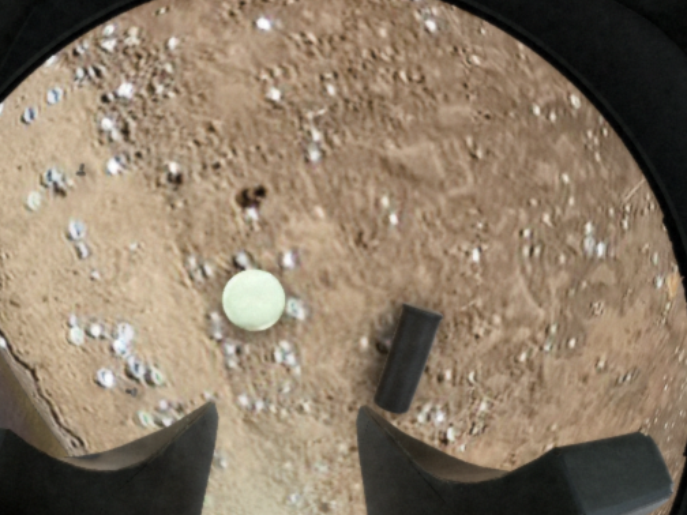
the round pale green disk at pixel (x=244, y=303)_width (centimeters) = 3.5
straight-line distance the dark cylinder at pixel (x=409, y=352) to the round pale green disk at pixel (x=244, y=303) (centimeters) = 9.6
